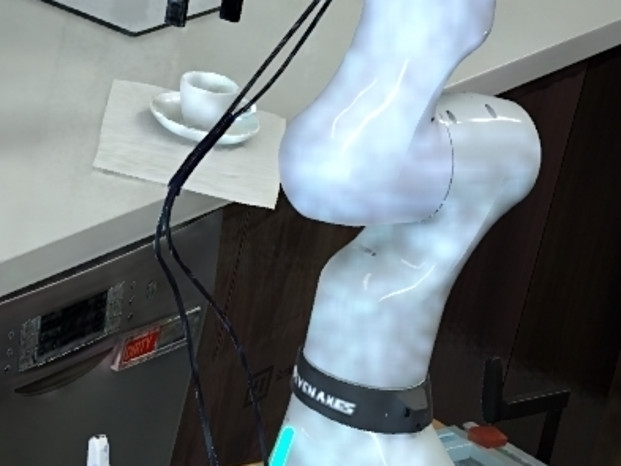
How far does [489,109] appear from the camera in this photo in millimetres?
3078

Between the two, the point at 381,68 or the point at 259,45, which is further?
the point at 259,45

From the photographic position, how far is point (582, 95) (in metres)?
4.494

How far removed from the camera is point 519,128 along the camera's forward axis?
308.2 cm

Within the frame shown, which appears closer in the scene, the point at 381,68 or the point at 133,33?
the point at 381,68

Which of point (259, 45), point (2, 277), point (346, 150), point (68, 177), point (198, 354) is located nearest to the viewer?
point (346, 150)

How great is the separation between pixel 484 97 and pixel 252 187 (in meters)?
0.554

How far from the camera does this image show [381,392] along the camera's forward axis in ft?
10.109

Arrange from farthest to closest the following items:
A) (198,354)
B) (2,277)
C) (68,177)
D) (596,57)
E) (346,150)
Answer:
(596,57) → (198,354) → (68,177) → (2,277) → (346,150)

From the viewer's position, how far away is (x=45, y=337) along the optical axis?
11.114ft

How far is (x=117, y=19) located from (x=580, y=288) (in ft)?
3.300

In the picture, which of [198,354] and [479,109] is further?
[198,354]

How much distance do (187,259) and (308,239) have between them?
31.9 centimetres

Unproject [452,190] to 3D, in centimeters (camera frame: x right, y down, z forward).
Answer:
(12.1, -3.6, 303.4)

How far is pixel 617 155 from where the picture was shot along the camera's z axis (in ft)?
15.387

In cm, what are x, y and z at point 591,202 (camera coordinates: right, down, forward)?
(36.7, -3.9, 467.1)

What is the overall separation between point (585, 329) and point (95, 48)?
1159mm

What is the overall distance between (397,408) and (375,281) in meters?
0.113

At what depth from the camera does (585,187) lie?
4628mm

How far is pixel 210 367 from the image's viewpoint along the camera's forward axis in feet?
12.492

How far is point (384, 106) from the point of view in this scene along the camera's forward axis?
9.779ft

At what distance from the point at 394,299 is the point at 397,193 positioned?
10.9cm

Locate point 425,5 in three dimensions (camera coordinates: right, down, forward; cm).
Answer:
(9.6, -18.9, 297.9)
